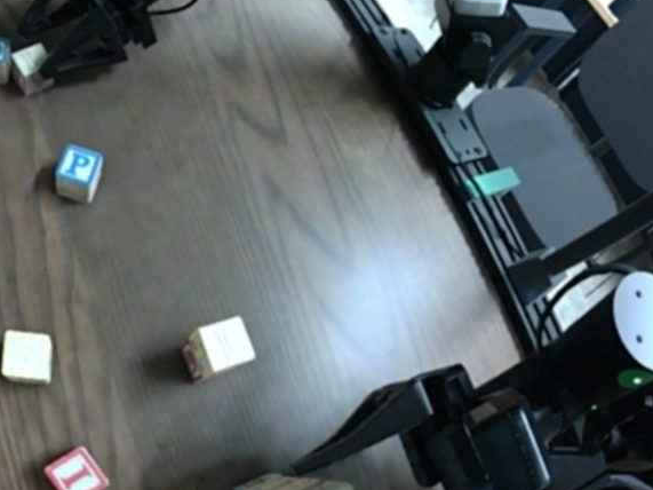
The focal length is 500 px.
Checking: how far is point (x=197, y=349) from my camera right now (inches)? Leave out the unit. 12.8
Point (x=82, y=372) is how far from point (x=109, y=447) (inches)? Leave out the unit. 2.2
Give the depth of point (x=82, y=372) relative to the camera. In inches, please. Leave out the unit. 12.5
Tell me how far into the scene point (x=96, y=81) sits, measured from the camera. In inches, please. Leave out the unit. 16.2
